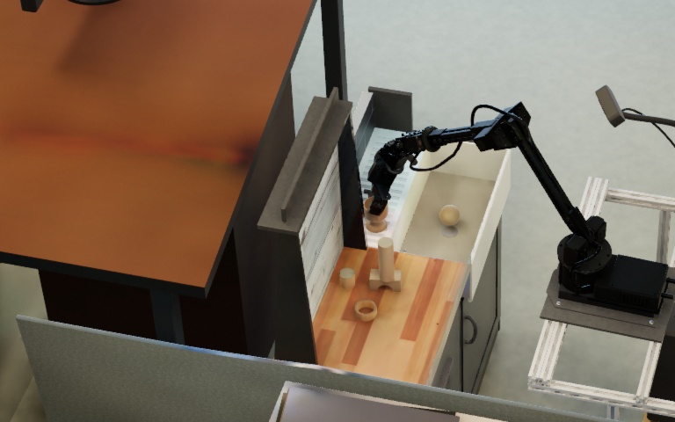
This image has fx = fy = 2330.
**Question:** Find the depth of the tall wooden cylinder seen at (384,276). I need it in centimetres. Format: JSON
**Answer:** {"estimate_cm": 438}

**Question:** Is point (370,58) nearer the camera than point (240,365), or is it the reverse? Format: JSON
**Answer:** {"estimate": "point (240,365)"}

**Question:** From where the camera is, is point (424,366) the more distant one compared to point (512,21)? Format: JSON
**Answer:** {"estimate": false}

**Question:** how far is point (541,208) from the tall wooden cylinder seen at (384,276) in real life
I need it in centimetres. Format: JSON
**Answer:** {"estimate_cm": 104}

**Question:** I'd like the distance from the camera to point (566,405). I need it in centimetres. Format: JSON
**Answer:** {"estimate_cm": 490}

**Question:** If I'm looking through this camera, how far away is point (541,208) in centimetres? Format: JSON
**Answer:** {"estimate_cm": 534}

